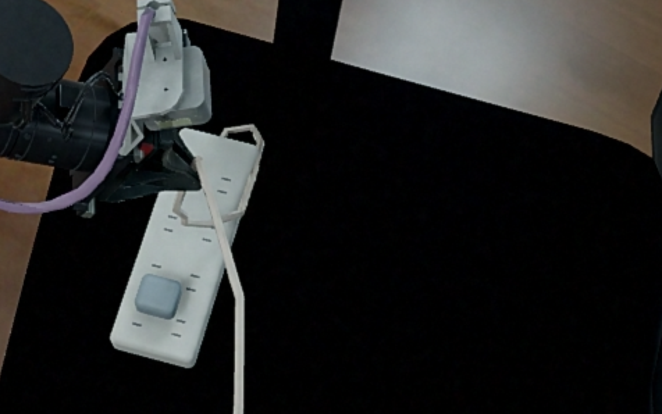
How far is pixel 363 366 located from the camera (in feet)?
3.31

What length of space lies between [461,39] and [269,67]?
2.362 ft

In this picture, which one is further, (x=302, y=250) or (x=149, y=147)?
(x=302, y=250)

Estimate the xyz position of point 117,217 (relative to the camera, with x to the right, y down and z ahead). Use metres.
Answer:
(-0.185, 0.009, 1.046)

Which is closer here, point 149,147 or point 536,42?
point 149,147

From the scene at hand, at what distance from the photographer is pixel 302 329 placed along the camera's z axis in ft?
3.34

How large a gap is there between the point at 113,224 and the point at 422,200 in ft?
0.89

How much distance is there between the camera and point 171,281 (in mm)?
971

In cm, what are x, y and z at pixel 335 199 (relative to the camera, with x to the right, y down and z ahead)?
(0.4, -0.7, 106.3)

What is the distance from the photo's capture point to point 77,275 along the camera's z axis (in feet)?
3.37

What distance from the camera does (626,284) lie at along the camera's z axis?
1.04 m

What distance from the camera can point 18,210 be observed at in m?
0.70

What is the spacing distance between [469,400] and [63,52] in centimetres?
48.6

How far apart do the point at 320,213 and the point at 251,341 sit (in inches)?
5.08

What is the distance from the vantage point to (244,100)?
3.572ft

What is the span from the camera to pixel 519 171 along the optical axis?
1.08m

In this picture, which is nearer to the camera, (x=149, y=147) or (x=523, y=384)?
(x=149, y=147)

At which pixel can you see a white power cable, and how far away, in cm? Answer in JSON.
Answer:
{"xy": [177, 210], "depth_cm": 88.9}
